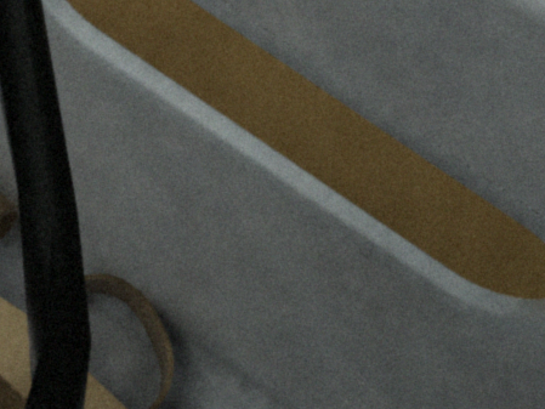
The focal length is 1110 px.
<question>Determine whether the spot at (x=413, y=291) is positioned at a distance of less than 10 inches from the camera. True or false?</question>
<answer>True.</answer>
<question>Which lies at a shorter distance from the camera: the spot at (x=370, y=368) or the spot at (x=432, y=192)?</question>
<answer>The spot at (x=370, y=368).</answer>
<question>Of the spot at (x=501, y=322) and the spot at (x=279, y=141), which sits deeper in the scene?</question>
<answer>The spot at (x=279, y=141).</answer>
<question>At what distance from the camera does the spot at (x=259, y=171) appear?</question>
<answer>About 7.4 inches.</answer>
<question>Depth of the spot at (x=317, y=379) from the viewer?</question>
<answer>About 9.5 inches.</answer>
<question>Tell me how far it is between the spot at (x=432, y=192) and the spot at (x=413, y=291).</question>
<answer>About 4.5 inches.</answer>
